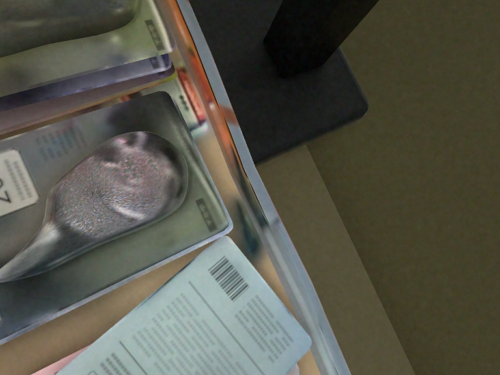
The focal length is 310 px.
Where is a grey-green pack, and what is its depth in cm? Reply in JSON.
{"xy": [148, 182], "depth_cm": 15.3}
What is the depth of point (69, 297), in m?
0.149
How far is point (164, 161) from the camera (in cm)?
15.8
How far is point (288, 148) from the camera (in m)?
1.018
